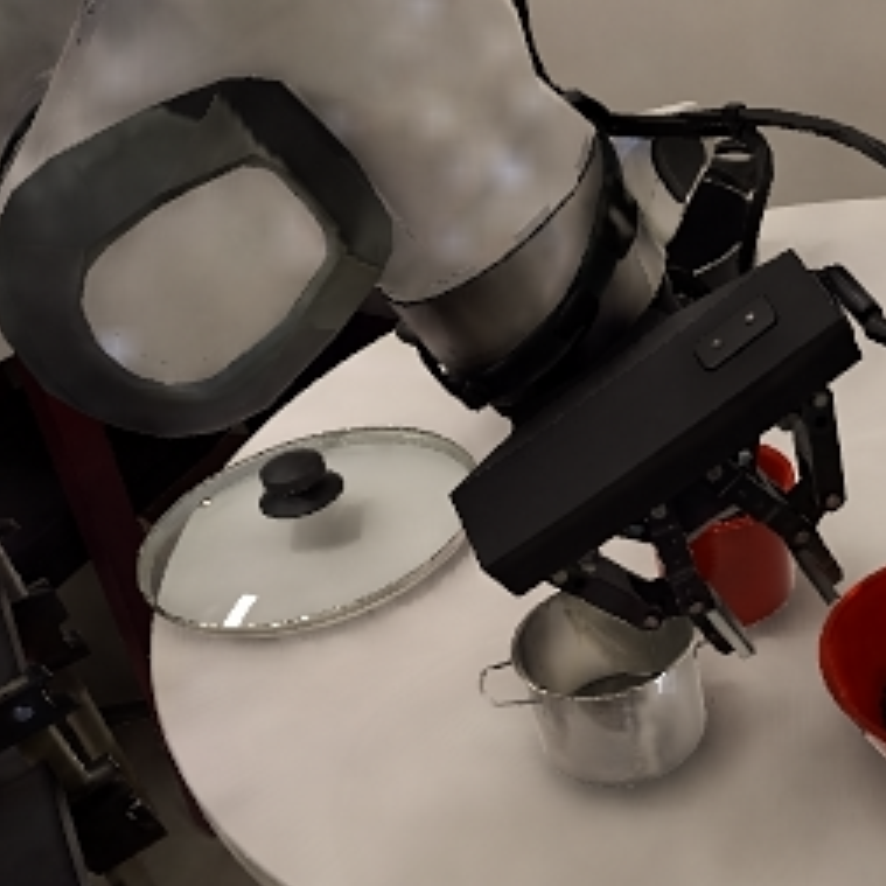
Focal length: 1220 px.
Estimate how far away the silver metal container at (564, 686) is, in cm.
63.5
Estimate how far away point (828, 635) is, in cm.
60.9
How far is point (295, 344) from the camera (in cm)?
35.5
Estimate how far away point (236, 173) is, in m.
0.323
